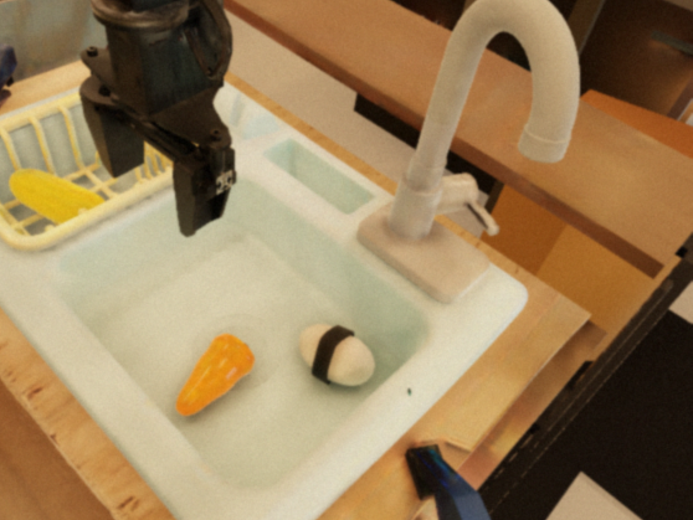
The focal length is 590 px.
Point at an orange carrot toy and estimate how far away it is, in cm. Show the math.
Pixel: (216, 379)
Edges: (176, 410), (243, 342)
Size in pixels = sqrt((243 - 176)^2 + (410 - 342)^2) = 95 px
True size ≈ 5.9 cm
Distance = focal length * true size / size in pixels = 590 * 5.9 / 95 = 36.6 cm
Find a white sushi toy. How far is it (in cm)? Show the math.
Pixel: (335, 343)
Edges: (300, 352), (372, 357)
Size in pixels = sqrt((372 - 300)^2 + (357 - 352)^2) = 72 px
True size ≈ 4.8 cm
Distance = focal length * true size / size in pixels = 590 * 4.8 / 72 = 39.3 cm
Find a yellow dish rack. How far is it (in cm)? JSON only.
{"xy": [143, 186], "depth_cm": 41.4}
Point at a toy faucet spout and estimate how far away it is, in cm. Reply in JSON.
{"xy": [554, 37], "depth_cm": 24.9}
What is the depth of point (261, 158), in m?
0.459
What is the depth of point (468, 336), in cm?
36.5
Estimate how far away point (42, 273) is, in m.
0.367
